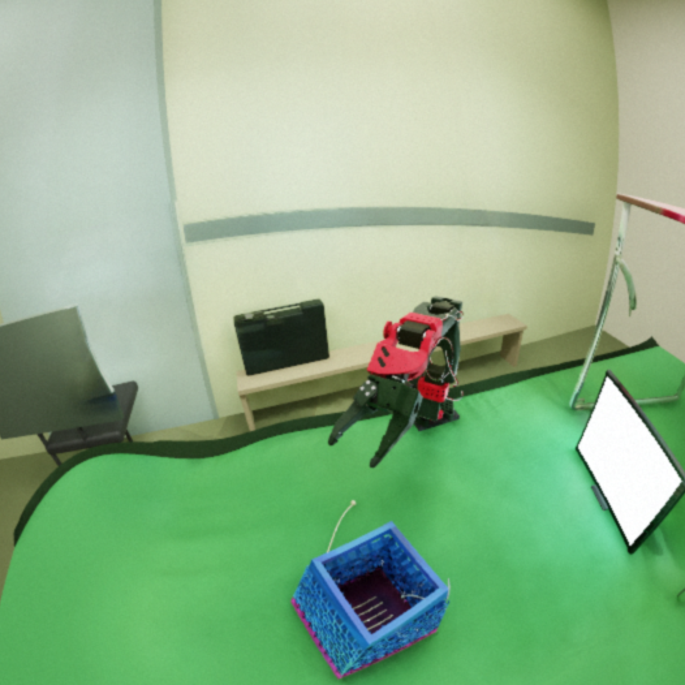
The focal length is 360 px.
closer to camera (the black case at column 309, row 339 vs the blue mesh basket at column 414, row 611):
the blue mesh basket
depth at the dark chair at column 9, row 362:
38.1 in
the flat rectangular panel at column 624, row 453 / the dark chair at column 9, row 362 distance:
70.3 in
